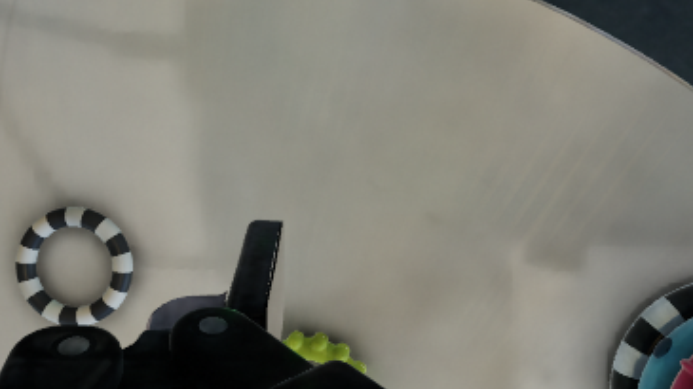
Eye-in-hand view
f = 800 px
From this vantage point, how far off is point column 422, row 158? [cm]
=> 39.2
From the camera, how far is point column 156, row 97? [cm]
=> 40.3
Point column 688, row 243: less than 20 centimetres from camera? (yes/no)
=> No.
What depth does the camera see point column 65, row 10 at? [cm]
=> 40.4
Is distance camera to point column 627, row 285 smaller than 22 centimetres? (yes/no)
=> No.
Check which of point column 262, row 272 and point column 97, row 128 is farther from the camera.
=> point column 97, row 128
